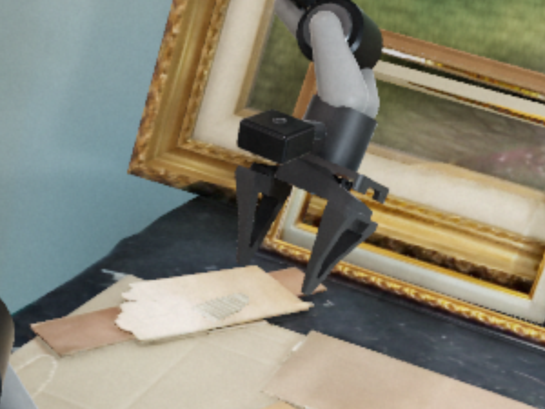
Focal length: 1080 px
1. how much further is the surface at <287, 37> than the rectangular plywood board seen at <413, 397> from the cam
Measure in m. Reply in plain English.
From the viewpoint, the surface at <287, 37> is farther than the rectangular plywood board seen at <413, 397> by approximately 0.294m.
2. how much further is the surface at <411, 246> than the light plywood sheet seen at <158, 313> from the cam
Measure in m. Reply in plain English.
From the viewpoint, the surface at <411, 246> is farther than the light plywood sheet seen at <158, 313> by approximately 0.200m.
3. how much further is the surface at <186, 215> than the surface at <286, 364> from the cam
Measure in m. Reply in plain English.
From the viewpoint, the surface at <186, 215> is farther than the surface at <286, 364> by approximately 0.278m.
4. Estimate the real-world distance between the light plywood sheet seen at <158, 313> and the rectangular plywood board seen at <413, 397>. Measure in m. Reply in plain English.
Measured point to point, the light plywood sheet seen at <158, 313> and the rectangular plywood board seen at <413, 397> are 0.249m apart.
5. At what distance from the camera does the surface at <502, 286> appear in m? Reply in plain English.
The estimated depth of the surface at <502, 286> from the camera is 1.158m.
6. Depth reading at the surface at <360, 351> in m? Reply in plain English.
In this image, the depth of the surface at <360, 351> is roughly 1.044m.
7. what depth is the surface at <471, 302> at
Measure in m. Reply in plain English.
The surface at <471, 302> appears at a camera distance of 1.158m.
